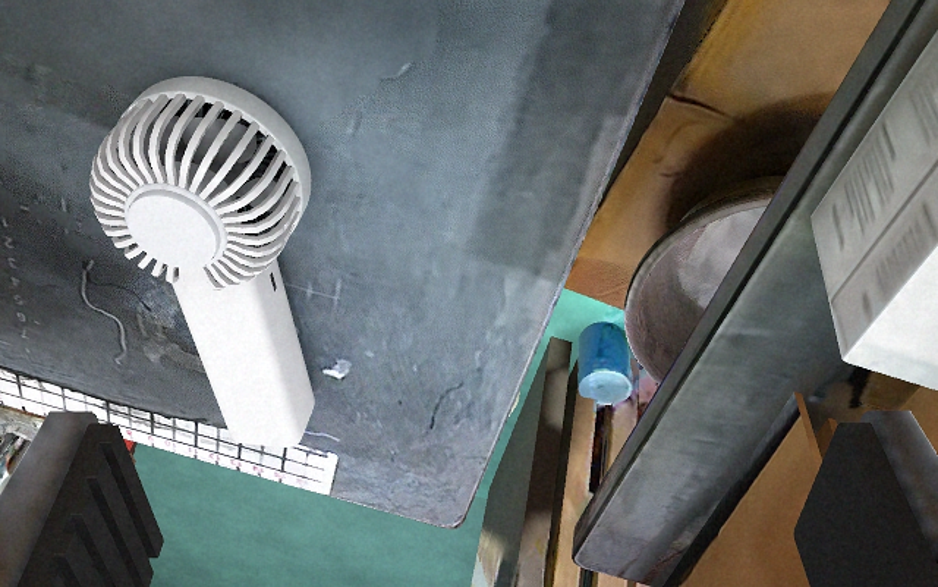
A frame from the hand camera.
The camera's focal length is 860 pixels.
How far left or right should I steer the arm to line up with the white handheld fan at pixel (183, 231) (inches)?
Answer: 3.3 inches left.
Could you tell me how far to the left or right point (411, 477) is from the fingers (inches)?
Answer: 1.0 inches left.
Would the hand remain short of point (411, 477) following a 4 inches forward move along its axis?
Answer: Yes.
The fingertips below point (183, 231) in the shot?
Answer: Yes.
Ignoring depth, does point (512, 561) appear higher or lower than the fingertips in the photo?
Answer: Lower.
